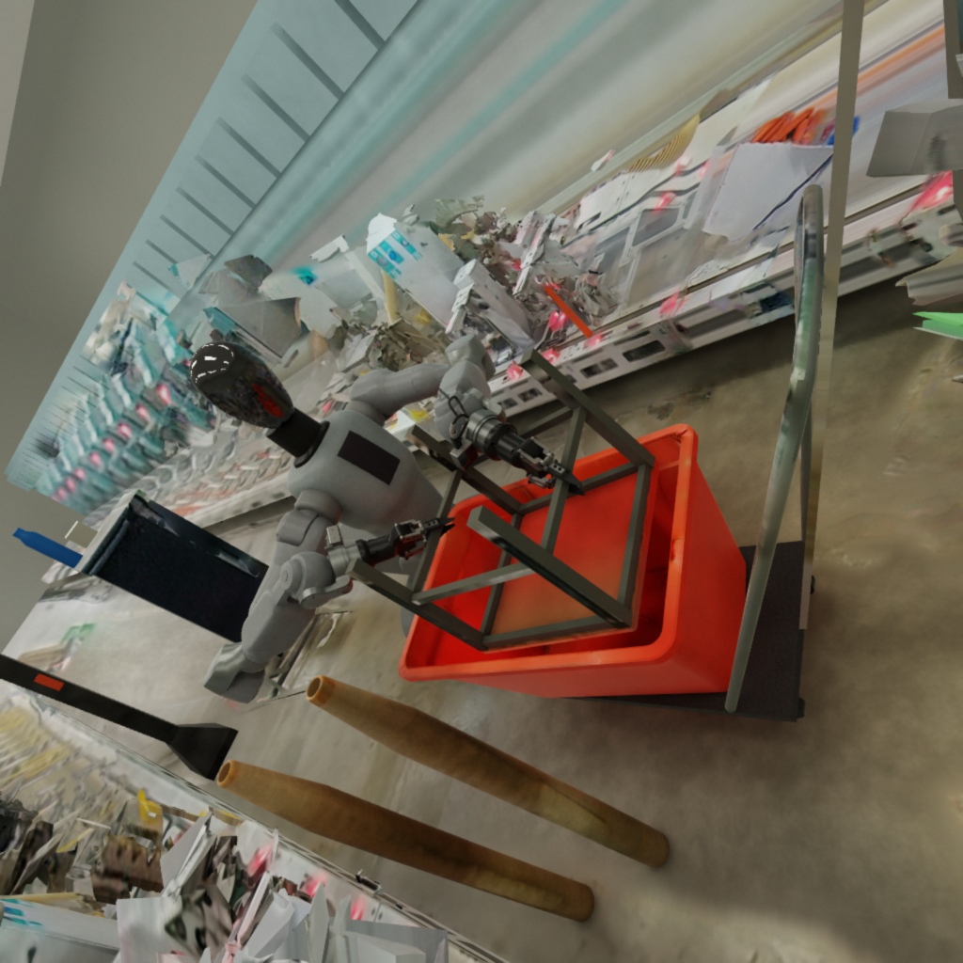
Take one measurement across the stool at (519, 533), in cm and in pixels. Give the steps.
Actual size ≈ 52.1 cm
Edge pixels: (458, 639), (595, 403)
Apparent size = √((595 − 458)² + (639 − 403)²) = 273 px
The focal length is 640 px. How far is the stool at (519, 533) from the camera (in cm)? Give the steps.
Distance from the camera = focal length × actual size ÷ apparent size = 640 × 52.1 ÷ 273 = 122.1 cm
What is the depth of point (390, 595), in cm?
117.6
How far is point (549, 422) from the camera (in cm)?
117.4
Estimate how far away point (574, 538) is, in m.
1.258
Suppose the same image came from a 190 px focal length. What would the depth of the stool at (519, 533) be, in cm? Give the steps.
Distance from the camera = focal length × actual size ÷ apparent size = 190 × 52.1 ÷ 273 = 36.3 cm
